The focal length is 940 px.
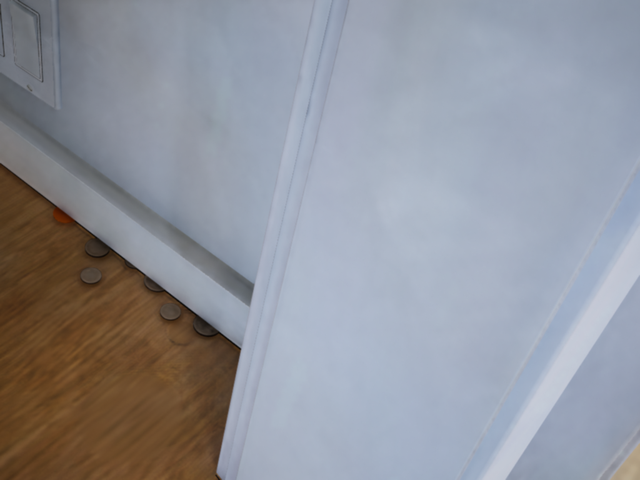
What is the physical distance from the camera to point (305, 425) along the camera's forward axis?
557 mm

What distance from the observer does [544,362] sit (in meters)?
0.420

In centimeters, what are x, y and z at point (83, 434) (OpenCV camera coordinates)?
(-17.5, 14.3, 69.7)

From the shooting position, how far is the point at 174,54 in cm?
66.6

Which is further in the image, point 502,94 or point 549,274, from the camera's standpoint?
point 549,274

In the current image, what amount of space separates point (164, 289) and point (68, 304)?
0.080 m

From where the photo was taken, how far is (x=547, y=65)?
334 mm

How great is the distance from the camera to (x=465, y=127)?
37.1 cm

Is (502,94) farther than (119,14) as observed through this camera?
No

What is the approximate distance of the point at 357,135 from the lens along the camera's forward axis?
41.0 cm

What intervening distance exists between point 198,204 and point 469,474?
0.338m

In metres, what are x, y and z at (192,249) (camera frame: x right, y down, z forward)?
(-0.103, 0.008, 0.765)

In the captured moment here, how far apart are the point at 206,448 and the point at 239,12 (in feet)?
1.053

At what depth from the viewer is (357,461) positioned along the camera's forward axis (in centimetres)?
54.1

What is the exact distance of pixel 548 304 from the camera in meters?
0.390

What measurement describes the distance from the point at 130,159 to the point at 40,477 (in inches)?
10.17

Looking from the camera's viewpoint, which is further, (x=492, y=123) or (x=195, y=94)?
(x=195, y=94)
